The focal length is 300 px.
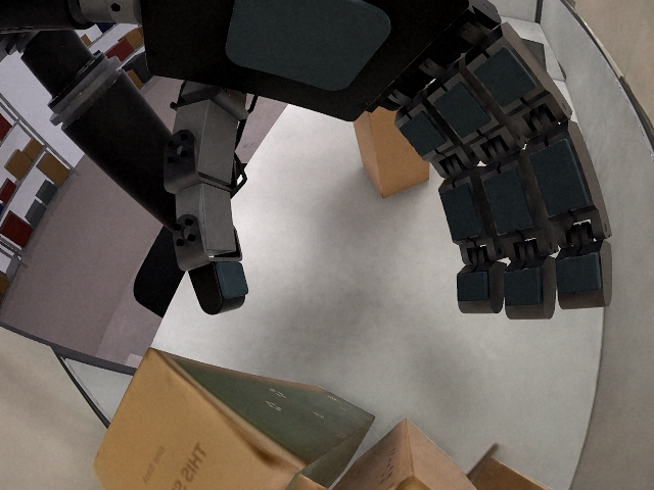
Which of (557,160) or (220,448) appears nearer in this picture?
(220,448)

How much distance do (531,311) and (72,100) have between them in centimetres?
59.9

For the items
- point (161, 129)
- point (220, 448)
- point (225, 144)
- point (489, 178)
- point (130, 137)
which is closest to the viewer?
point (220, 448)

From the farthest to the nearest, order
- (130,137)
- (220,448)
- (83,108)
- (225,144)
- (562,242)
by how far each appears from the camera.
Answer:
1. (130,137)
2. (83,108)
3. (225,144)
4. (562,242)
5. (220,448)

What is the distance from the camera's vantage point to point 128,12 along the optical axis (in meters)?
0.08

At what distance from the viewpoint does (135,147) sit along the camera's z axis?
1.440 ft

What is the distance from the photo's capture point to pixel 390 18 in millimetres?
91

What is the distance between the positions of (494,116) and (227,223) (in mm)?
150

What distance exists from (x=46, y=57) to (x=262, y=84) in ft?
1.50

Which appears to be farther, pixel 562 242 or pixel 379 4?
pixel 562 242

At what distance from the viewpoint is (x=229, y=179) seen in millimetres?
169

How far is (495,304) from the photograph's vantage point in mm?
148

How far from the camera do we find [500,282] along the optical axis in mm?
153

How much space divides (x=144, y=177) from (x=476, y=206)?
55.0 cm

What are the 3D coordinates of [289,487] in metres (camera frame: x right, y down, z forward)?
(-0.009, 0.060, 0.057)

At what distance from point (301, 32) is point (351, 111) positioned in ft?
0.20

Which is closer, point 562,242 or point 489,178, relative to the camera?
point 562,242

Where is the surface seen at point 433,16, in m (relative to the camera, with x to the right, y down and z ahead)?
(0.040, -0.086, 0.086)

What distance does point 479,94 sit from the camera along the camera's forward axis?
0.12 meters

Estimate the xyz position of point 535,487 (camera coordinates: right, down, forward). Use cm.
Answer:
(11.7, 13.6, 10.1)

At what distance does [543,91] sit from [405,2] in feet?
0.23

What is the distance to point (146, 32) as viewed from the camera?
95 millimetres

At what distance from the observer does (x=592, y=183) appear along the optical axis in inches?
3.75
